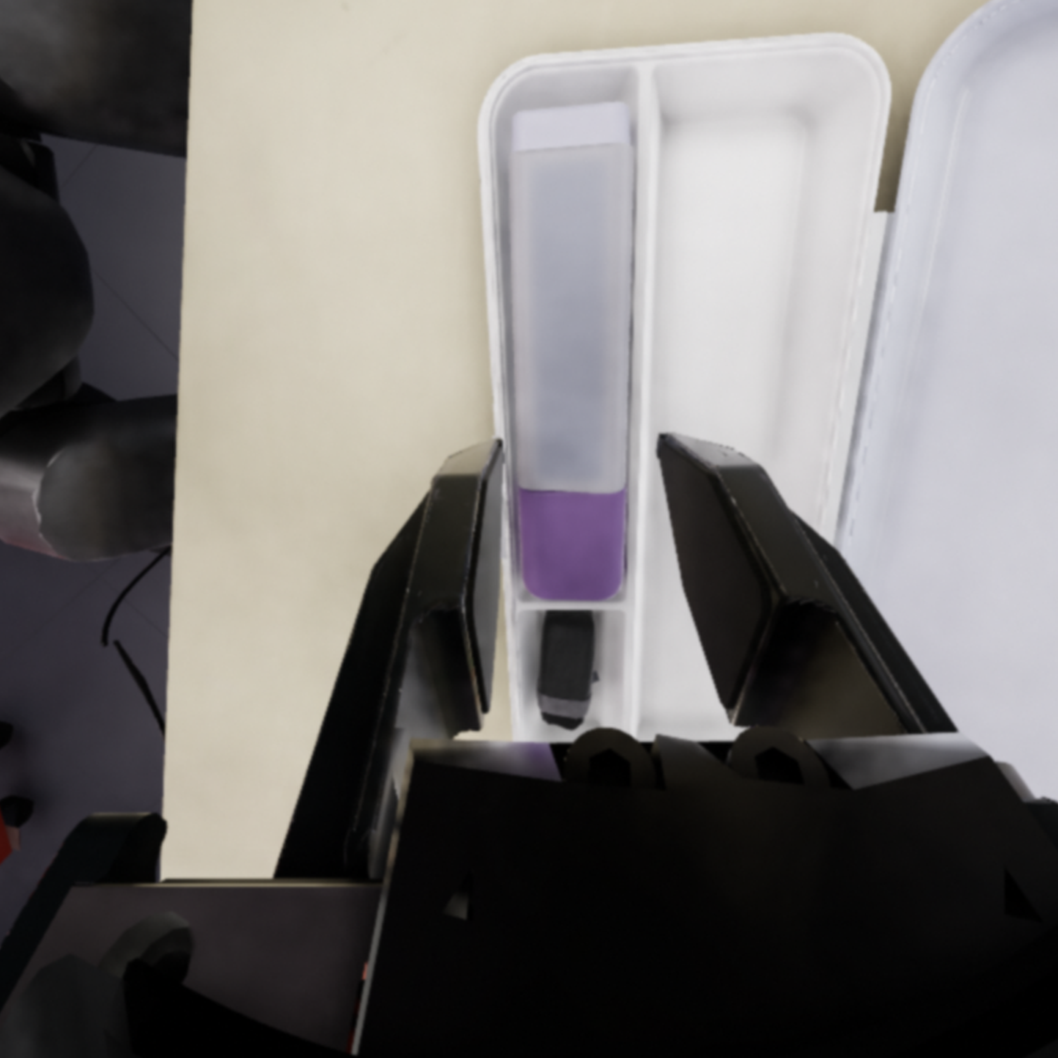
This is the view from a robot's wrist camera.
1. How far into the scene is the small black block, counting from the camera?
roughly 15.8 centimetres
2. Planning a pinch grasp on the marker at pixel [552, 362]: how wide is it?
roughly 2.6 centimetres
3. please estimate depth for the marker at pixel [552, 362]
roughly 11.9 centimetres
